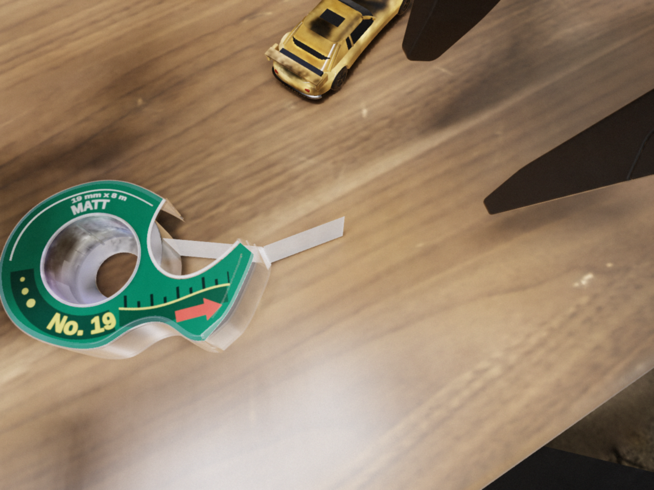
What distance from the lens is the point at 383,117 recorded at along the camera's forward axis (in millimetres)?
182

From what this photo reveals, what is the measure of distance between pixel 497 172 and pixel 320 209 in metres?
0.071

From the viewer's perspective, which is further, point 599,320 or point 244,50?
point 244,50

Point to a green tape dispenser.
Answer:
(50, 285)

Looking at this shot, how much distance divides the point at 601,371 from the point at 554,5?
6.32 inches

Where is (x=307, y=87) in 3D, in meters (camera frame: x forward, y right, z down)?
(0.175, -0.008, -0.062)

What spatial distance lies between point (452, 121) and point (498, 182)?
1.25 inches

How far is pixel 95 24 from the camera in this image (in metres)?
0.197

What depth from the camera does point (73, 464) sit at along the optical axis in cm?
14.1

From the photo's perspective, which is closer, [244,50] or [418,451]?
[418,451]

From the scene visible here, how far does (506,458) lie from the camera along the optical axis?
141 millimetres

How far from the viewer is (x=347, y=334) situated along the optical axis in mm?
154

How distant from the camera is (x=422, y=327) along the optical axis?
155 millimetres

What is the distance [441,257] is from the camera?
163mm

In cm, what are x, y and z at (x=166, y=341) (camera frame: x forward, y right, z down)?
(15.3, -5.6, 3.3)

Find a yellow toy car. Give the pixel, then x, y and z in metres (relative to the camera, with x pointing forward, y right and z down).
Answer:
(342, 35), at (0.173, 0.006, -0.082)

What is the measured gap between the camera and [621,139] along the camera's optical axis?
0.070 m

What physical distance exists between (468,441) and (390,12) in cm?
16.8

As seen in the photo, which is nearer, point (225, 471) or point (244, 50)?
point (225, 471)
